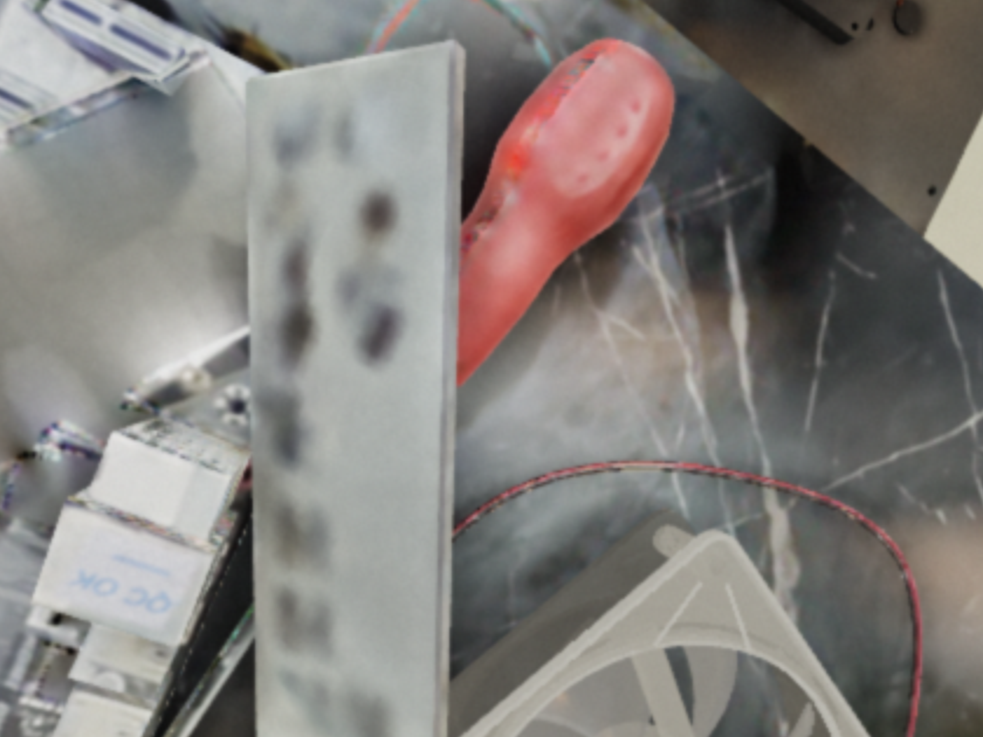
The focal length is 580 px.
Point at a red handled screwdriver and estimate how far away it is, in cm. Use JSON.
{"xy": [614, 129], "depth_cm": 12.2}
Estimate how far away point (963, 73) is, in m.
0.566
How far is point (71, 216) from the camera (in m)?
0.123
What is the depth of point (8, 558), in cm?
12.9
